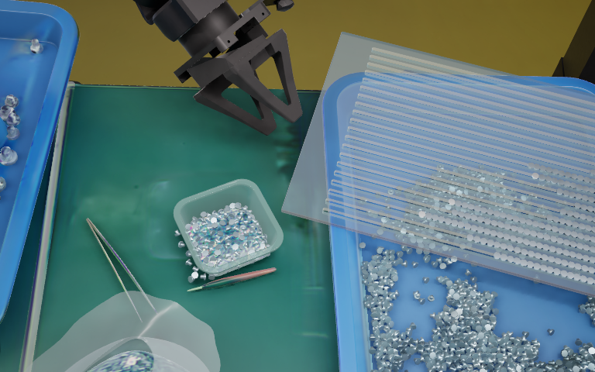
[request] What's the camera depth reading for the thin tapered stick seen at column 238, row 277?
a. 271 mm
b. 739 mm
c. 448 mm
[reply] b.
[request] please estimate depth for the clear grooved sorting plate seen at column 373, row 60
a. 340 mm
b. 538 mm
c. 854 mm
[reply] c.
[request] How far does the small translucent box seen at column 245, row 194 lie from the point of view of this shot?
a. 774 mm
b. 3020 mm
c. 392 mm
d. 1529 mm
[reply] a.
